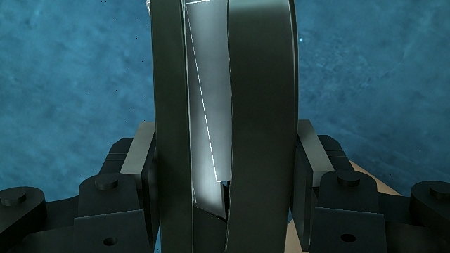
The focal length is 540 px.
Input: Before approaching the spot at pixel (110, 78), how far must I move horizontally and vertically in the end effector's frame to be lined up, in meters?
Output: left: 0.080 m / down: 0.043 m
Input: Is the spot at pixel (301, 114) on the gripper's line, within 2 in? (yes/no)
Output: no
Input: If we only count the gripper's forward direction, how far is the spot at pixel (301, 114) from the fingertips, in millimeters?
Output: around 210 mm
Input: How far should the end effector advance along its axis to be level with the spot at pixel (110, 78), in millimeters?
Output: around 226 mm
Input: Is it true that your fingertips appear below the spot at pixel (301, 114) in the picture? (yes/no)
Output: yes
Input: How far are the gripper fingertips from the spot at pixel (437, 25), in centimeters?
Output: around 24.7 cm
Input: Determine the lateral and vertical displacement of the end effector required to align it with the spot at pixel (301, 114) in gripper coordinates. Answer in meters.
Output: right: 0.056 m / down: 0.065 m
